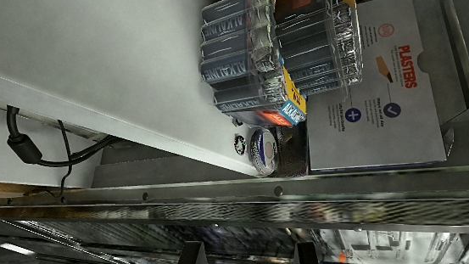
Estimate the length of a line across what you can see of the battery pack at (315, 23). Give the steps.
True size ≈ 4.6 cm
Opposite edges: (274, 27), (357, 19)
Size in the image = √((357 - 274)² + (27 - 19)²) = 83 px
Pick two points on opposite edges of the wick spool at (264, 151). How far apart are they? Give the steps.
True size ≈ 4.2 cm
Opposite edges: (264, 128), (264, 174)
Size in the image = 174 - 128 = 46 px
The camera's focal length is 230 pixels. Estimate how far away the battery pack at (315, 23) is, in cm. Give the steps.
Distance = focal length · true size / size in the image = 230 · 4.6 / 83 = 12.7 cm
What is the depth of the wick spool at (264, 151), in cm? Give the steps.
Distance = focal length · true size / size in the image = 230 · 4.2 / 46 = 21.0 cm
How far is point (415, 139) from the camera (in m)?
0.174
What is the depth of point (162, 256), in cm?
45.6
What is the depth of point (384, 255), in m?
0.266
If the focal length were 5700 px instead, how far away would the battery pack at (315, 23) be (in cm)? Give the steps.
Distance = focal length · true size / size in the image = 5700 · 4.6 / 83 = 315.9 cm
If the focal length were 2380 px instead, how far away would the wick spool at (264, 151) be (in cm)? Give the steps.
Distance = focal length · true size / size in the image = 2380 · 4.2 / 46 = 217.3 cm
